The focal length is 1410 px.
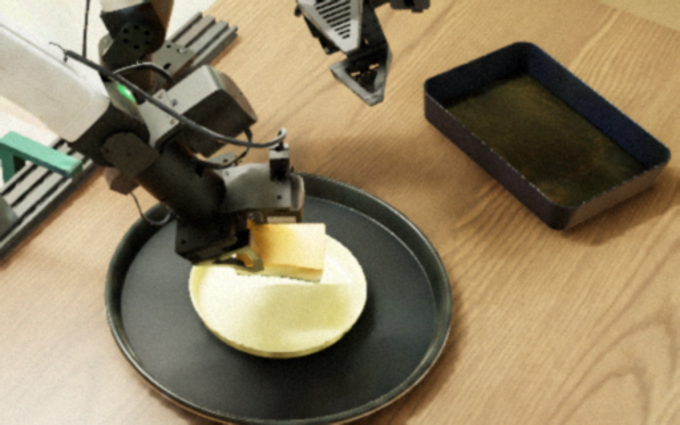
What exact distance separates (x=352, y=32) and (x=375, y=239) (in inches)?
10.74

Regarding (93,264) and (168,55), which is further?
(168,55)

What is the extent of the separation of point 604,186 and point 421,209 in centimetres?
22.4

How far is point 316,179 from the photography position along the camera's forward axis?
1.602 m

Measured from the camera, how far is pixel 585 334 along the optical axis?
4.905 ft

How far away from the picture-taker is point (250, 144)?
122.2 centimetres

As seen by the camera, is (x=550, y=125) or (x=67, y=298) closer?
(x=67, y=298)

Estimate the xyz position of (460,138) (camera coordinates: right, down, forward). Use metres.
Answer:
(0.143, -0.087, 1.677)

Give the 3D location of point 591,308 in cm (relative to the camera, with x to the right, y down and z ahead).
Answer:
(27.1, 10.4, 152.3)

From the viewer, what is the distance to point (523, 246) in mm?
1584

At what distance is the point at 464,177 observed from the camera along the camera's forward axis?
1.660 meters

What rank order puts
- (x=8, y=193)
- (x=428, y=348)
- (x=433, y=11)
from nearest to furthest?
(x=428, y=348), (x=8, y=193), (x=433, y=11)

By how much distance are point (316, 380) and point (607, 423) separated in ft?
0.963

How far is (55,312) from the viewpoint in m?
1.457

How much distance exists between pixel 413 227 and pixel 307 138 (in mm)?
206

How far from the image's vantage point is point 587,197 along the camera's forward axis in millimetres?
1643

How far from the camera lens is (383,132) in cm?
170.8
